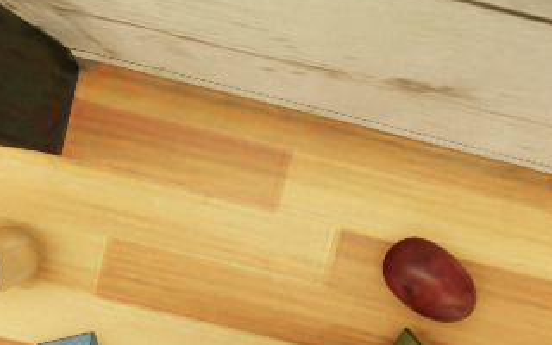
[request] Which one is deeper in the image, point (16, 4) or the dark red egg at (432, 290)?
[reply] The dark red egg at (432, 290).
[request] From where this photo was taken, how far away is point (485, 161)?
[reply] 186 mm.
[request] distance from camera to point (254, 278)?
[reply] 183 mm.
[request] In terms of distance from the camera, does point (42, 290) exceed point (328, 16)?
[reply] Yes.
[request] Looking at this photo, what's the depth of point (207, 295)?
[reply] 183 mm.
[request] How far apart, point to point, are point (254, 278) and the dark red egg at (432, 290)?
[reply] 80 mm.
[request] Please tell me the depth of point (256, 344) as seen from the camera.
[reply] 183 mm.
